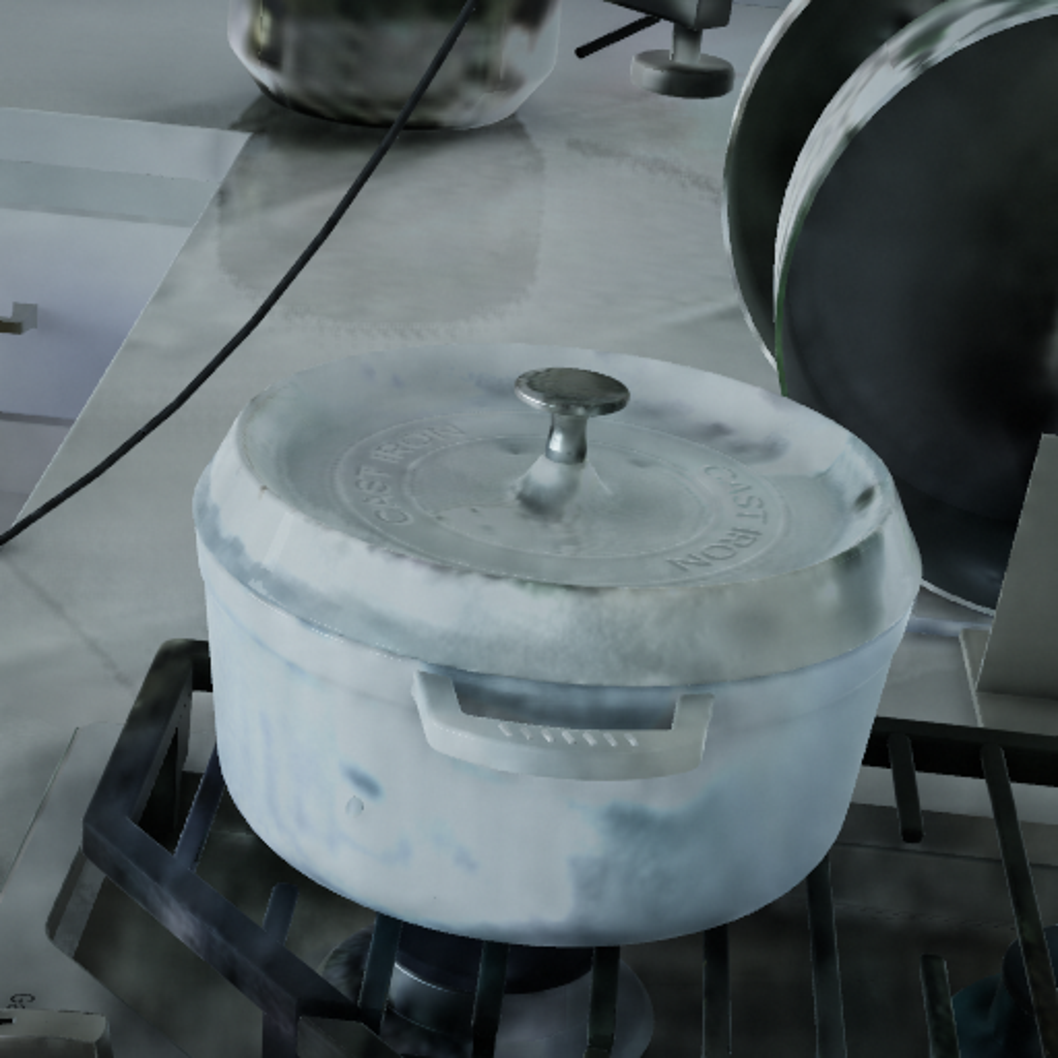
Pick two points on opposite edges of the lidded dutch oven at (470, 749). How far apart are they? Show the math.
Actual size ≈ 20.8 cm
Edges: (215, 723), (853, 788)
Size in pixels = √((853 - 215)² + (788 - 723)²) = 641 px
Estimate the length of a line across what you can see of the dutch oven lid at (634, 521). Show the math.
Actual size ≈ 23.2 cm
Edges: (200, 478), (919, 550)
Size in pixels = √((919 - 200)² + (550 - 478)²) = 723 px
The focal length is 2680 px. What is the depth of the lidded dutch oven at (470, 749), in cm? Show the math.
Depth = focal length · actual size / size in pixels = 2680 · 20.8 / 641 = 87.0 cm
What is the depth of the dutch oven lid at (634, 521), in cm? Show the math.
Depth = focal length · actual size / size in pixels = 2680 · 23.2 / 723 = 86.0 cm
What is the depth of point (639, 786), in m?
0.811
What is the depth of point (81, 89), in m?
1.999
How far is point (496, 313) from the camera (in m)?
1.598
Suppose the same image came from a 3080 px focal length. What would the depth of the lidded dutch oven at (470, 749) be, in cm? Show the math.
Depth = focal length · actual size / size in pixels = 3080 · 20.8 / 641 = 99.9 cm
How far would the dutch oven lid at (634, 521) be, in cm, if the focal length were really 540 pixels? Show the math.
Depth = focal length · actual size / size in pixels = 540 · 23.2 / 723 = 17.3 cm
